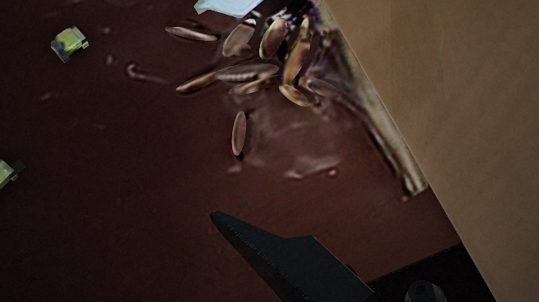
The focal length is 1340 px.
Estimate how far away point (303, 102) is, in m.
0.600
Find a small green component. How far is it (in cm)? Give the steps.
Position in the image: (67, 44)
Edge pixels: (55, 53), (82, 33)
Size in the image = √((82 - 55)² + (53 - 33)²) = 34 px
True size ≈ 1.5 cm
Distance from the camera = focal length · true size / size in the image = 1340 · 1.5 / 34 = 59.1 cm
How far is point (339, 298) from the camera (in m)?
0.321
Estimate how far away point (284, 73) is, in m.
0.606
